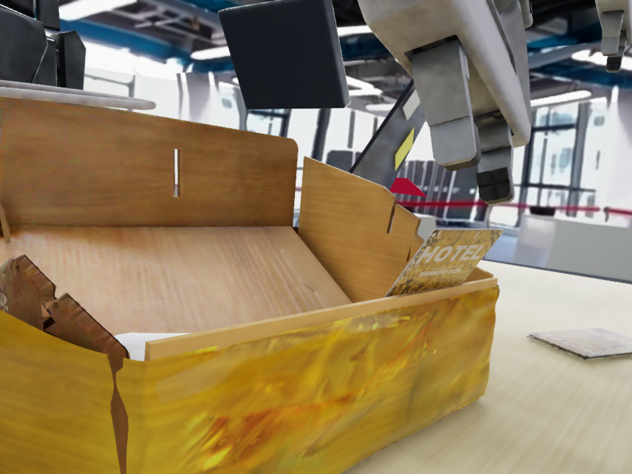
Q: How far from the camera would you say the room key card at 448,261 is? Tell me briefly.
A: About 0.211m.
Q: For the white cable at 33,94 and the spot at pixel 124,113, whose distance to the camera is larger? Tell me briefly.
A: Probably the spot at pixel 124,113.
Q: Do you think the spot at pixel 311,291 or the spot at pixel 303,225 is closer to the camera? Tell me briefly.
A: The spot at pixel 311,291, by the look of it.
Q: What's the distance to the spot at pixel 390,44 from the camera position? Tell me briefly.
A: About 0.208m.
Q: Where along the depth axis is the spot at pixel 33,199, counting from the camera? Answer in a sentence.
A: It's about 0.240m away.
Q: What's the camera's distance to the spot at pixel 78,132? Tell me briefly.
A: Approximately 0.250m.
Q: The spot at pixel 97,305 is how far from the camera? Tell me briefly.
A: 0.224m from the camera.
